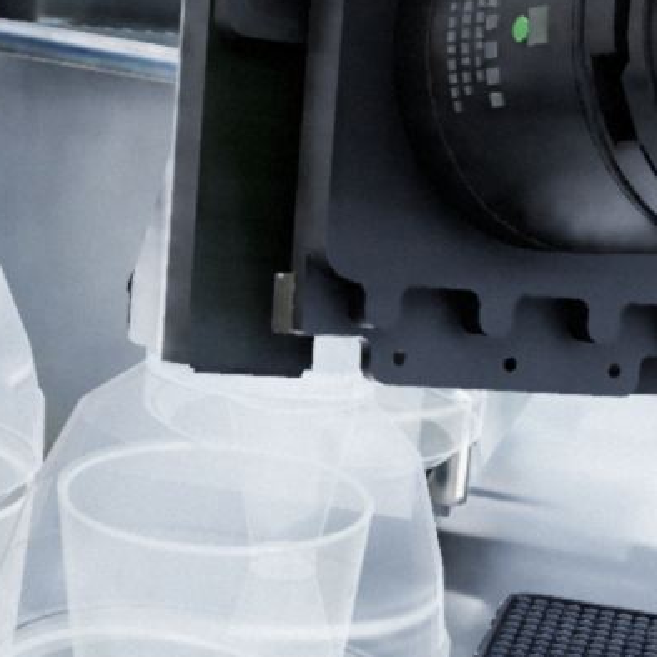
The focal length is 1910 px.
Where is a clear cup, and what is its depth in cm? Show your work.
Position in the image: (285, 631)
Opposite edges: (6, 546), (443, 622)
Apparent size = √((443 - 6)² + (622 - 546)²) = 444 px
Actual size ≈ 8.6 cm
Depth = focal length × actual size / apparent size = 1910 × 8.6 / 444 = 37.0 cm
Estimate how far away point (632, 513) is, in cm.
83.9
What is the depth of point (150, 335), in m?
0.353
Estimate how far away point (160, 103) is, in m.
0.684
